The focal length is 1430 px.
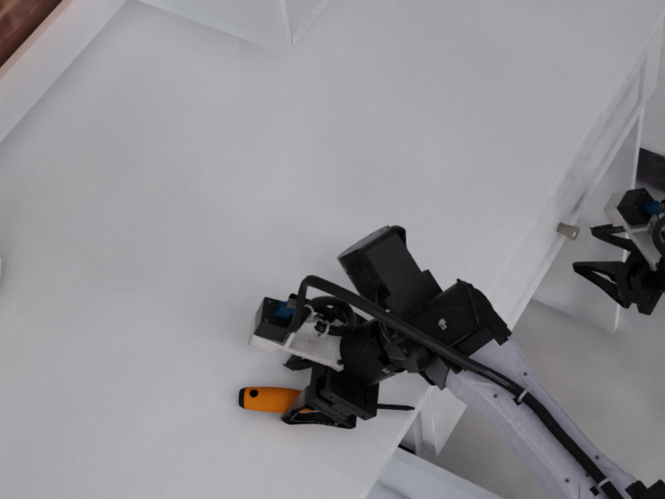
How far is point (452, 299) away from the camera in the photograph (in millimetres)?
1237

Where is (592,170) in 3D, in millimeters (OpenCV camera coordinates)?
(315, -96, 1736)

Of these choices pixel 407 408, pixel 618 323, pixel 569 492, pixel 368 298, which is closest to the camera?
pixel 569 492

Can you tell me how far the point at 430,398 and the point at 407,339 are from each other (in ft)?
0.886

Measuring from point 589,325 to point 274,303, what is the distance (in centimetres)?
114.7

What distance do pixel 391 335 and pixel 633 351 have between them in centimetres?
111.5

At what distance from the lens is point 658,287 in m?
1.610

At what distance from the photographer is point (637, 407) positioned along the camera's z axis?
89.43 inches

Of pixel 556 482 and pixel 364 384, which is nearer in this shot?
pixel 556 482

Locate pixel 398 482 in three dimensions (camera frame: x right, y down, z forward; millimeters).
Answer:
(74, 258, 1589)

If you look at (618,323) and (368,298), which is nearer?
(368,298)

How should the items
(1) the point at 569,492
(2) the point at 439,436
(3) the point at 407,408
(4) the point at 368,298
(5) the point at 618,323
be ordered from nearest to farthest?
(1) the point at 569,492
(4) the point at 368,298
(3) the point at 407,408
(2) the point at 439,436
(5) the point at 618,323

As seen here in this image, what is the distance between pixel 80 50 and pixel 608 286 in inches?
27.79

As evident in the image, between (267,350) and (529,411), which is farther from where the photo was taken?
(267,350)

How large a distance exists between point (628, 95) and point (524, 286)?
0.290 metres

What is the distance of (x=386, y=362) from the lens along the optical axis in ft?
4.356

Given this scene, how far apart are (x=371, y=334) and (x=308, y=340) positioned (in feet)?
0.200

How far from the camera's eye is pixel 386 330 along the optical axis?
126.5cm

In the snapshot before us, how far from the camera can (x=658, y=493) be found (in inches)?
45.82

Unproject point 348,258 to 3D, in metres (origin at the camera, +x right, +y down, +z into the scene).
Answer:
(0.015, 0.008, 1.295)

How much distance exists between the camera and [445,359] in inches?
47.65

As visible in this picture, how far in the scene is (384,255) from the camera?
4.182ft

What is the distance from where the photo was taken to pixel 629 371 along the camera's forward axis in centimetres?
231.1
